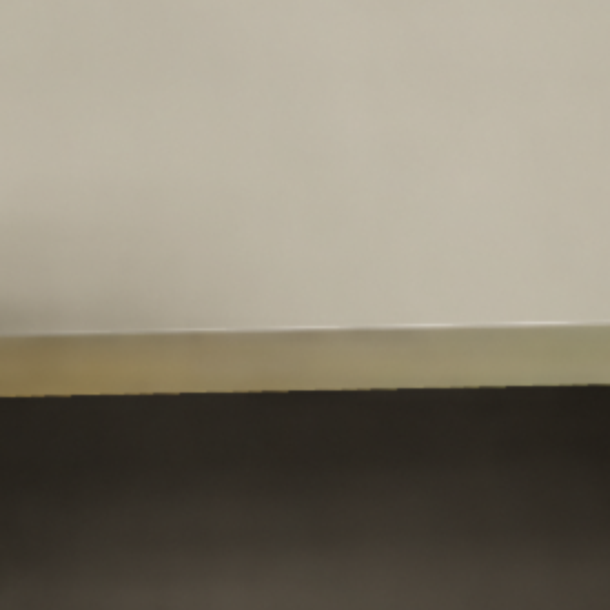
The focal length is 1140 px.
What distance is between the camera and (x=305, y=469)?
0.335 meters

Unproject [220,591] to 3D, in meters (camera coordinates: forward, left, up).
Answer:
(0.314, 0.023, -0.076)

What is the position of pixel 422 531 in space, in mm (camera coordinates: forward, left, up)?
(328, -32, -62)

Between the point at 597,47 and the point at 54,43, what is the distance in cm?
7.3

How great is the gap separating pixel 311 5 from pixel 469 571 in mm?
206

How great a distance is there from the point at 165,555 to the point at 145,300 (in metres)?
0.204

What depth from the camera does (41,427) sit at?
13.20 inches

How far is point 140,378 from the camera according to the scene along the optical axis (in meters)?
0.133

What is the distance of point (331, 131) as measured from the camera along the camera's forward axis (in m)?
0.142

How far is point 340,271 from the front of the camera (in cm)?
13.1

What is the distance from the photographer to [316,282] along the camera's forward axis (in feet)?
0.427

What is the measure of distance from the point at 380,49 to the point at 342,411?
8.08 inches

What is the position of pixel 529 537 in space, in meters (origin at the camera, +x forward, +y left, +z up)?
(0.329, -0.061, -0.063)

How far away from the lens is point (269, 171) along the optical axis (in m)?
0.138

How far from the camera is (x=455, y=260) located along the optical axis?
0.436 ft

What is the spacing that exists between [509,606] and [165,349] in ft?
0.707

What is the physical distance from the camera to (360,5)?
0.155 metres
